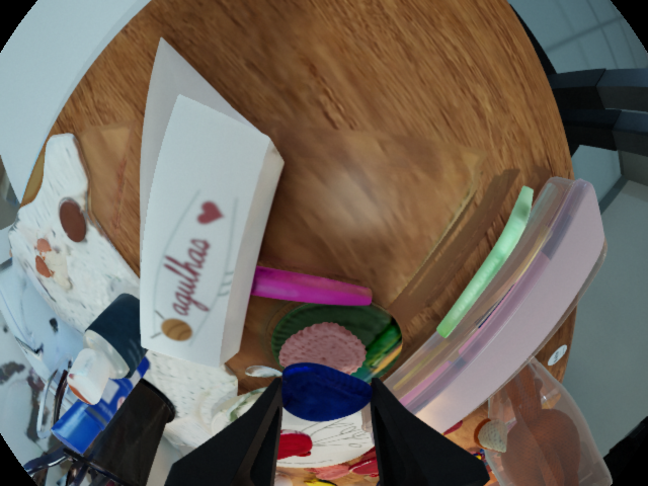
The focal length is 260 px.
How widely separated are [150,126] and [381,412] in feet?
0.537

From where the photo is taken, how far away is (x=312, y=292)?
0.403 ft

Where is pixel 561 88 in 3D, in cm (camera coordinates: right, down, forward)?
(46.7, -30.3, 28.7)

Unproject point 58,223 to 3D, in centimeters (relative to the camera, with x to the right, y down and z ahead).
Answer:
(-18.4, -1.4, 11.1)

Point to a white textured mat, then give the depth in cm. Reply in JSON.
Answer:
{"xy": [87, 272], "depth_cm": 12.5}

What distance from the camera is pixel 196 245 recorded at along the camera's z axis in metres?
0.090

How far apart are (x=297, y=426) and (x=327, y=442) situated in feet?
0.145

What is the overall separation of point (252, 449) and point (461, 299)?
11.5 cm

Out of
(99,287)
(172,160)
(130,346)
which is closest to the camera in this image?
(172,160)

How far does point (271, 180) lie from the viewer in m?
0.100

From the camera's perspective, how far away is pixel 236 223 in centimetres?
9.0

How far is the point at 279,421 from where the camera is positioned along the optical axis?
0.339 ft

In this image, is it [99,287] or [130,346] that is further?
[99,287]

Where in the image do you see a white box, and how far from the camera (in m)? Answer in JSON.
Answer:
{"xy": [216, 171], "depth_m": 0.083}

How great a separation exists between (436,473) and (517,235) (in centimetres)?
10.8

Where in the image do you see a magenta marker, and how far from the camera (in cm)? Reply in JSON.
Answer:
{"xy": [299, 288], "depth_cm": 12.2}

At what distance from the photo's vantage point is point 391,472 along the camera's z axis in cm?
7.9

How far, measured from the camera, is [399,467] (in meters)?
0.081

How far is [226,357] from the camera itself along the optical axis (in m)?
0.114

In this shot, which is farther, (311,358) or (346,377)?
(311,358)
